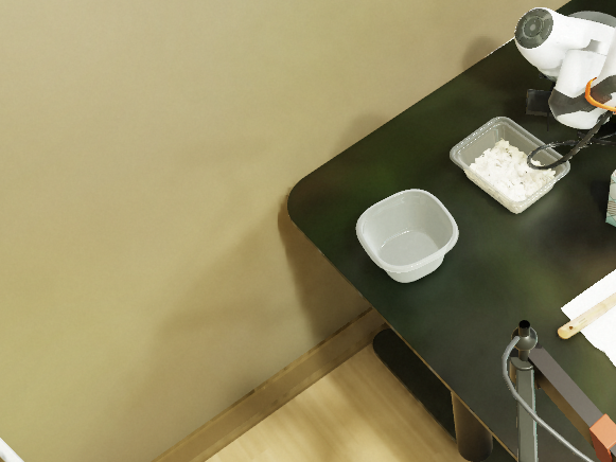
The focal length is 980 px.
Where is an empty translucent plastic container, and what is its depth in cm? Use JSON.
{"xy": [406, 236], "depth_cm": 179.6}
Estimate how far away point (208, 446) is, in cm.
236.1
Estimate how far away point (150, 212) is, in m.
1.757
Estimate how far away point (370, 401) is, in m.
2.383
